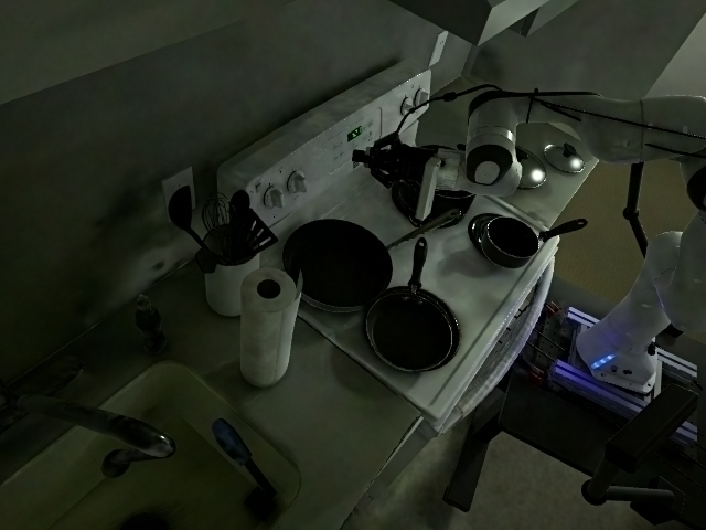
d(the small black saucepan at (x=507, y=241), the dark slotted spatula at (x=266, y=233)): 78 centimetres
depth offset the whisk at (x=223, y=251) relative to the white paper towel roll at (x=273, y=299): 22 centimetres
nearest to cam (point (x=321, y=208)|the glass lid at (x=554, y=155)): point (x=321, y=208)
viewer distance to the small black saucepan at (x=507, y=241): 140 centimetres
